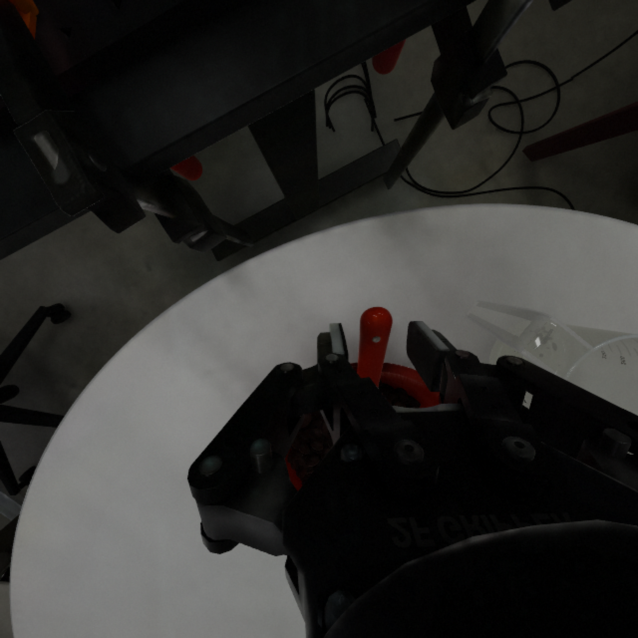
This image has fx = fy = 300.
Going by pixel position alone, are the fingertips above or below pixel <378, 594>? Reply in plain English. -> The fingertips appear above pixel <378, 594> in the image.
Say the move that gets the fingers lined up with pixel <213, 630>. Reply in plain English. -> Needs 5.5 inches left and 13.6 inches down to point at pixel <213, 630>.
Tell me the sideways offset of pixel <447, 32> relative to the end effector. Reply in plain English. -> Best guess: 2.0 inches right.
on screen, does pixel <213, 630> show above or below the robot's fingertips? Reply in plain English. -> In the photo, pixel <213, 630> is below the robot's fingertips.
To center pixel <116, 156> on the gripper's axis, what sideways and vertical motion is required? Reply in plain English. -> 5.2 inches left and 3.6 inches up to line up with pixel <116, 156>.
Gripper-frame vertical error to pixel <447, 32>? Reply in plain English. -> Offset is 6.5 inches up.
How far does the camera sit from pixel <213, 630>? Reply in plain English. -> I'd estimate 12.3 inches.
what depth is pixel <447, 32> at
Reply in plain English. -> Around 7.2 inches.
